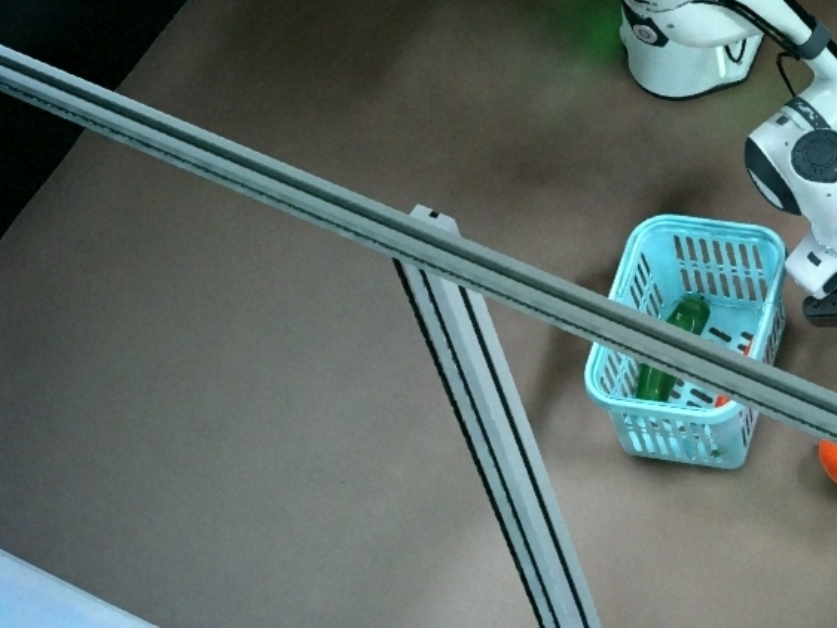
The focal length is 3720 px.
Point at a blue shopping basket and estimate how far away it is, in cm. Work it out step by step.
Location: (770, 247)
Edge pixels: (624, 248), (783, 301)
Apparent span = √((783 − 624)² + (301 − 248)²) = 168 px
Real span ≈ 20.8 cm
Depth = focal length × real span / apparent span = 3720 × 20.8 / 168 = 460.6 cm
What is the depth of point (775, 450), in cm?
444.2
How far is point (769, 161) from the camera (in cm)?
426.8
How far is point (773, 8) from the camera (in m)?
4.211
